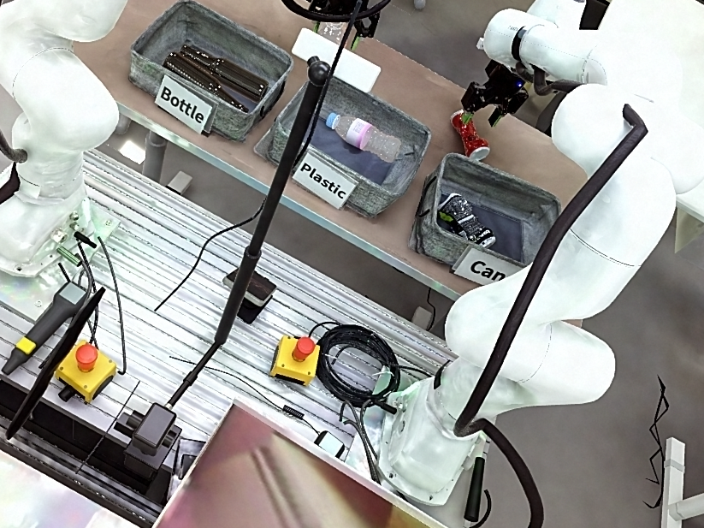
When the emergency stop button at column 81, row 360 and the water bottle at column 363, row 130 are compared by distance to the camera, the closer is the emergency stop button.
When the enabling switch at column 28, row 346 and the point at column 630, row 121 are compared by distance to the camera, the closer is the point at column 630, row 121.
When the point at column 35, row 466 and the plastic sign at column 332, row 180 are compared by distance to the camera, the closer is the plastic sign at column 332, row 180.
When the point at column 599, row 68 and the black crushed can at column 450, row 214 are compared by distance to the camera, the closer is the point at column 599, row 68.
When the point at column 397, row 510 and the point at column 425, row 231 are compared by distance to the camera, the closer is the point at column 397, row 510.
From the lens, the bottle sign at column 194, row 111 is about 127 centimetres away.
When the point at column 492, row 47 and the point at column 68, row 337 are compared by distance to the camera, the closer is the point at column 68, row 337.
